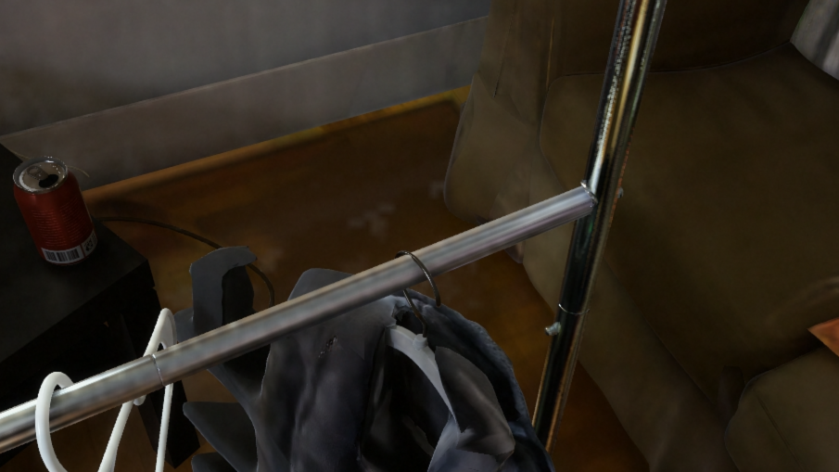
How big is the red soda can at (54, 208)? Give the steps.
Actual size: about 12.8 cm
Edge pixels: (32, 157), (78, 263)
Size in the image = sqrt((78 - 32)^2 + (263 - 157)^2) = 116 px
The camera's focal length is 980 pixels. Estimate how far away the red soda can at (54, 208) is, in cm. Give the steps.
Distance = focal length * actual size / size in the image = 980 * 12.8 / 116 = 108.1 cm
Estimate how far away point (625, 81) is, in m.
0.58
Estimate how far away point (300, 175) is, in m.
1.84
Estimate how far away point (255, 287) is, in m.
1.68
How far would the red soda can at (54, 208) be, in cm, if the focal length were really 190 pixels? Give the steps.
Distance = focal length * actual size / size in the image = 190 * 12.8 / 116 = 21.0 cm
